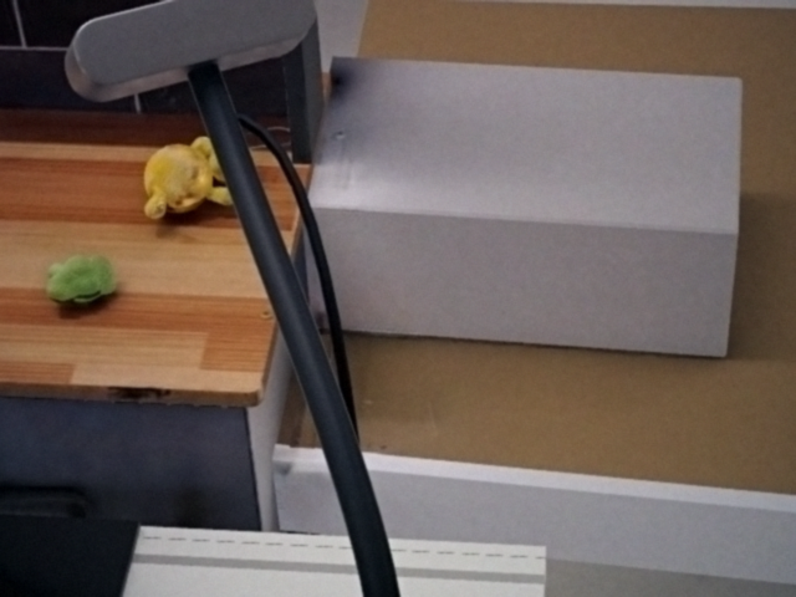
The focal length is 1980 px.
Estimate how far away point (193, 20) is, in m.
0.695
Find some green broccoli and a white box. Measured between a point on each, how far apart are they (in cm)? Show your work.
Green broccoli: at (82, 277), depth ≈ 111.0 cm
White box: at (453, 233), depth ≈ 121.4 cm
Difference across the image ≈ 21.3 cm
Depth difference = 121.4 - 111.0 = 10.4 cm
Total distance = sqrt(difference across the image^2 + depth difference^2) = sqrt(21.3^2 + 10.4^2) = 23.7 cm
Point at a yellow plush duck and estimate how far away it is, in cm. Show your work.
Pixel: (183, 166)
Edges: (177, 144), (189, 209)
Size in the image = sqrt((189 - 177)^2 + (209 - 144)^2) = 66 px
Real size ≈ 3.9 cm
Depth = focal length * real size / size in the image = 1980 * 3.9 / 66 = 117.0 cm
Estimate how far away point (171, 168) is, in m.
1.161
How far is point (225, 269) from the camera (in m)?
1.147
